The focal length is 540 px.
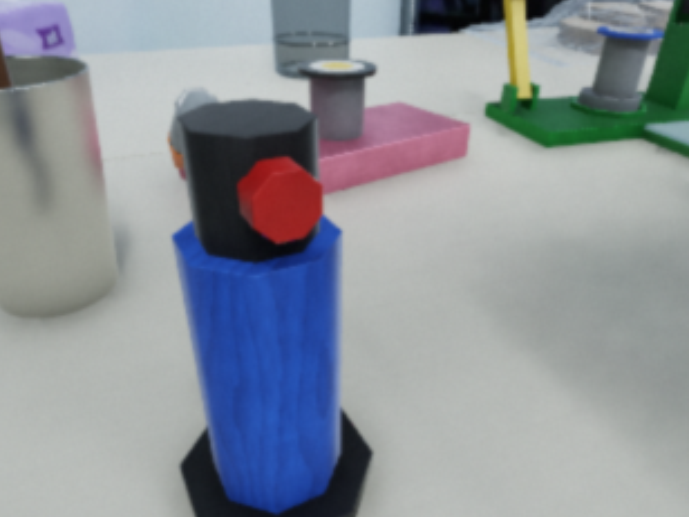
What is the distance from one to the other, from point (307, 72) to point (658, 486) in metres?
0.248

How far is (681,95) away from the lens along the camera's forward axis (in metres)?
0.423

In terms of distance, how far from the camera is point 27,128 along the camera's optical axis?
0.542 ft

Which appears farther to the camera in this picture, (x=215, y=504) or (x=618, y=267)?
(x=618, y=267)

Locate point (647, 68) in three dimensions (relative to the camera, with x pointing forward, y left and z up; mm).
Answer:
(645, -360, 220)

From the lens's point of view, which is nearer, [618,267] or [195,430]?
[195,430]

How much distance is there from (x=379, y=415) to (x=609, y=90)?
1.178 feet

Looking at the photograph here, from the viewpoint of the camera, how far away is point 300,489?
122 millimetres

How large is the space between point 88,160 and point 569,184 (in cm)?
26.0

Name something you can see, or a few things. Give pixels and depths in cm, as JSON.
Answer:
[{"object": "press", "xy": [681, 126], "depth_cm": 39.1}, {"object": "torch", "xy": [285, 383], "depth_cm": 10.4}, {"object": "pink rectangular block", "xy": [421, 144], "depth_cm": 33.0}, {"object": "grey cylinder", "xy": [336, 77], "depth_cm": 29.2}, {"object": "metal cup", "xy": [54, 211], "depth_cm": 18.1}]

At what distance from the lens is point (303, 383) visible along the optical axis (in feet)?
0.350

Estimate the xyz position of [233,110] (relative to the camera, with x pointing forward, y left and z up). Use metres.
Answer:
(0.096, 0.019, 0.025)

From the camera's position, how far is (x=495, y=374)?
0.574 feet

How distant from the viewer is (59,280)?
0.632 feet

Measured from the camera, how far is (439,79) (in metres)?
0.573

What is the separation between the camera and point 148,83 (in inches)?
21.08

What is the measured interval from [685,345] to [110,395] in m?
0.197
